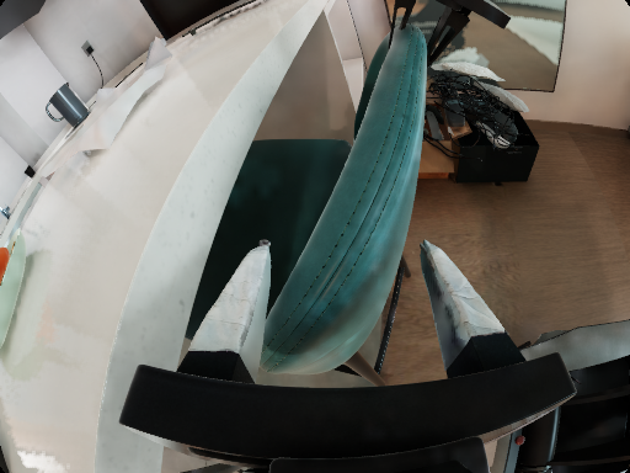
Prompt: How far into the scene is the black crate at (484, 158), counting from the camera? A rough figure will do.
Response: About 89 centimetres from the camera.

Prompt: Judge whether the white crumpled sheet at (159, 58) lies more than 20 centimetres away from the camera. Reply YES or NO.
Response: YES

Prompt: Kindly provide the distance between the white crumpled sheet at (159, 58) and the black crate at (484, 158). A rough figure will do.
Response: The distance is about 109 centimetres.

